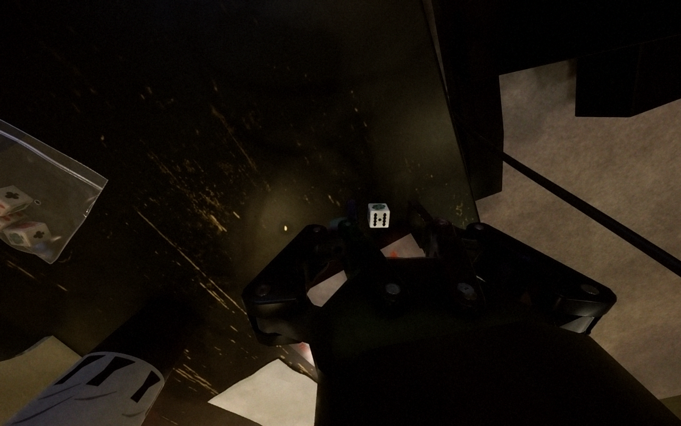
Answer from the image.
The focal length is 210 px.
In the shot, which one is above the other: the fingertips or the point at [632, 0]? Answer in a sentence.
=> The point at [632, 0] appears above the fingertips in the shot.
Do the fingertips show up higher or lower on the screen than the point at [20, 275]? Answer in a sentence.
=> In the camera image, the fingertips appear higher than the point at [20, 275].
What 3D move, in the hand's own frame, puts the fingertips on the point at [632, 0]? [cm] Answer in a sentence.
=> For the tool tip to get to the point at [632, 0], move it 17.0 centimeters right, 14.1 centimeters up and 4.2 centimeters forward.
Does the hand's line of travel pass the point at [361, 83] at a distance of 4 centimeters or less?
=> No.
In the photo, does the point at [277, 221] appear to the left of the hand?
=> Yes.
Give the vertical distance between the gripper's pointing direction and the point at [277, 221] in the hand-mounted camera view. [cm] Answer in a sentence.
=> Aligning the fingers with the point at [277, 221], as seen in the wrist camera, takes a vertical move of 1.7 centimeters down.
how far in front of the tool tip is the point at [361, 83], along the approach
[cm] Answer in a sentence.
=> The remaining forward travel before the fingers are even with the point at [361, 83] is 1.3 centimeters.
